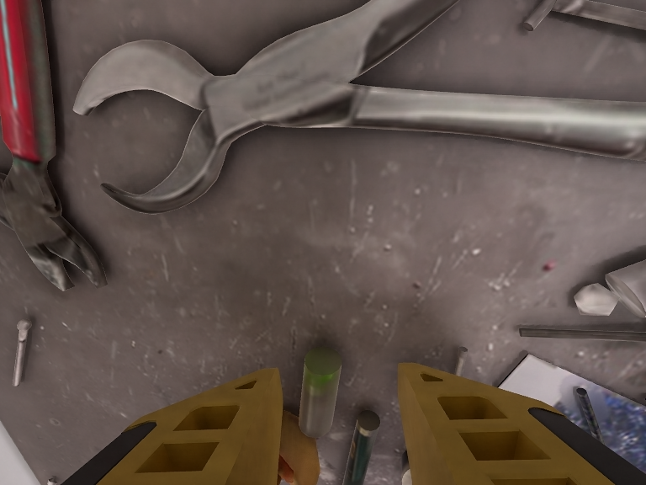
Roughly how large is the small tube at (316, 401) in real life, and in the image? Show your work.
Physical span ≈ 2.9 cm
Endpoints: (311, 436), (325, 347)
Span in the image = √((325 − 311)² + (436 − 347)²) = 90 px
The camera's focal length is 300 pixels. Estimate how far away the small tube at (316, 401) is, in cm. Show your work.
Depth = focal length × physical span ÷ span in the image = 300 × 2.9 ÷ 90 = 9.7 cm
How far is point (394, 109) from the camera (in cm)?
6.1
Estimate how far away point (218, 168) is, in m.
0.074
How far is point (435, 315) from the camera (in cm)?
8.7
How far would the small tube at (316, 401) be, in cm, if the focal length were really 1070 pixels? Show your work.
Depth = focal length × physical span ÷ span in the image = 1070 × 2.9 ÷ 90 = 34.5 cm
